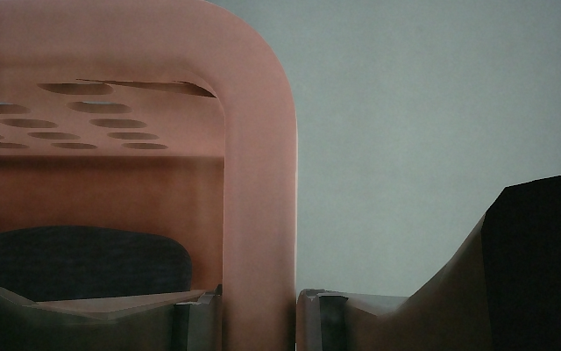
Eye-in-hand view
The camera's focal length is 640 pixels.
Input: From the camera's point of view, is the spot at pixel column 466, row 57 more than 30cm away? True or false?
Output: false
Input: Order the spot at pixel column 152, row 108 and the spot at pixel column 445, row 254 by distance to the camera: which is closest?
Output: the spot at pixel column 152, row 108
Input: How far is the spot at pixel column 495, row 172 from where the picture was taken in centimetres?
Output: 21.5cm
Input: Check if the spot at pixel column 104, row 223 is closer to camera than the spot at pixel column 499, row 36. True or false?
Output: true
Input: Can you estimate how far the spot at pixel column 466, row 57 is from the spot at pixel column 285, row 177 in centimetres?
Output: 16.6cm
Input: Need depth of the spot at pixel column 285, row 177 from the camera. [centimetres]
Output: 7.6cm
